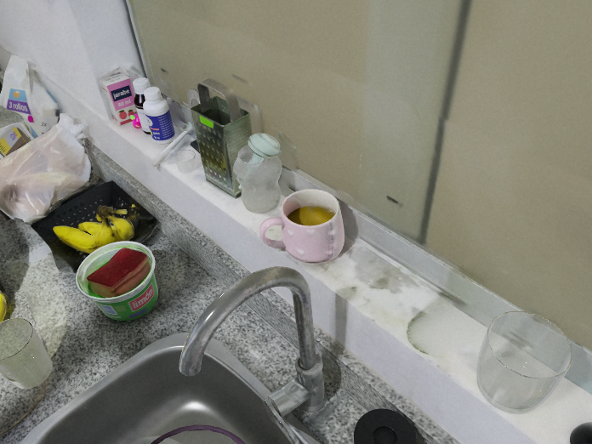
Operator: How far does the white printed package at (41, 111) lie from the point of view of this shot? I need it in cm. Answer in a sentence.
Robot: From the viewpoint of this photo, the white printed package at (41, 111) is 127.0cm away.
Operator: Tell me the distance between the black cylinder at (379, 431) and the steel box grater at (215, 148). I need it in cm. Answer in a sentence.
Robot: The direct distance between the black cylinder at (379, 431) and the steel box grater at (215, 148) works out to 51.2cm.
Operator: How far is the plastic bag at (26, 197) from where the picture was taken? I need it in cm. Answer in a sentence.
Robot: From the viewpoint of this photo, the plastic bag at (26, 197) is 109.4cm away.
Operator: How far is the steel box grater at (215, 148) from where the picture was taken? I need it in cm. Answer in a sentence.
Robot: The camera sees the steel box grater at (215, 148) at a depth of 84.3cm.
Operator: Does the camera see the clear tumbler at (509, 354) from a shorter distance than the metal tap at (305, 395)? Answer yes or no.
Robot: Yes.
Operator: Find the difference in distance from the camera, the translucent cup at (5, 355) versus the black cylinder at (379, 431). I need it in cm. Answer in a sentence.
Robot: Relative to the black cylinder at (379, 431), the translucent cup at (5, 355) is further back by 16.0cm.
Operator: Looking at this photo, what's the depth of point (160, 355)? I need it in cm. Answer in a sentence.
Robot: The photo places point (160, 355) at a depth of 90.2cm.
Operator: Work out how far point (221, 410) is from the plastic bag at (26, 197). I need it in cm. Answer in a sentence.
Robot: As the crow flies, point (221, 410) to the plastic bag at (26, 197) is 63.1cm.
